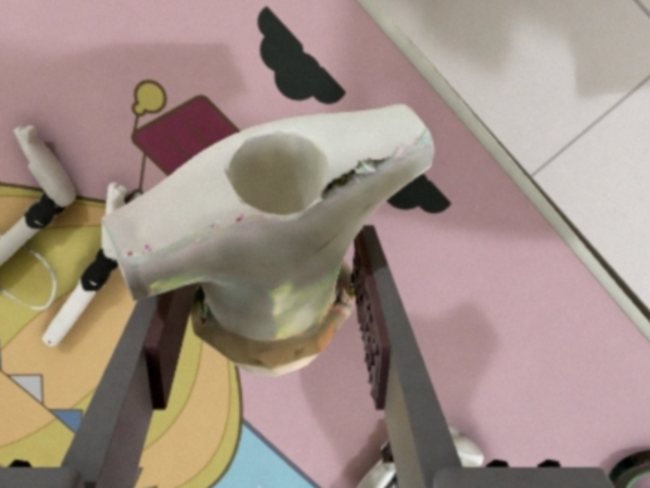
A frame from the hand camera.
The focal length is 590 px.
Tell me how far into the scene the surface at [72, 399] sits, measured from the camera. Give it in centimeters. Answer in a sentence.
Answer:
From the viewpoint of this photo, the surface at [72, 399] is 29.3 centimeters away.
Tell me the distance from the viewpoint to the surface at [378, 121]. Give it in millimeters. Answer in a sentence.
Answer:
From the lens, the surface at [378, 121] is about 138 millimeters away.
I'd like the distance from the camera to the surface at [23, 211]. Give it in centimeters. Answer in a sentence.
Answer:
Relative to the camera, the surface at [23, 211] sits at a depth of 24.9 centimeters.
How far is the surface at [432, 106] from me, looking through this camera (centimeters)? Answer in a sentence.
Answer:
Seen from the camera, the surface at [432, 106] lies at a depth of 21.7 centimeters.
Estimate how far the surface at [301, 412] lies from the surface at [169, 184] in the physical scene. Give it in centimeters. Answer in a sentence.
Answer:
A straight line from the surface at [169, 184] to the surface at [301, 412] would be 18.7 centimeters long.
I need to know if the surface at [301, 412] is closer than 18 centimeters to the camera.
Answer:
No.
